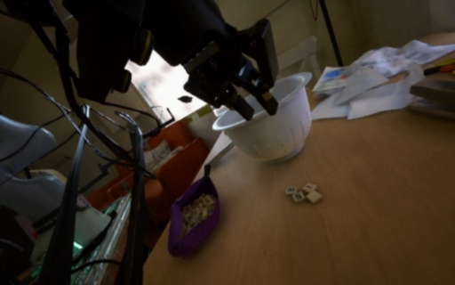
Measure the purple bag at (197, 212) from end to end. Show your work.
True size ≈ 17.7 cm
Opposite edges: (168, 248), (216, 189)
Size in pixels = √((216 − 168)² + (248 − 189)²) = 76 px
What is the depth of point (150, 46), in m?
0.11
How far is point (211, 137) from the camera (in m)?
1.82
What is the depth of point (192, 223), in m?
0.38
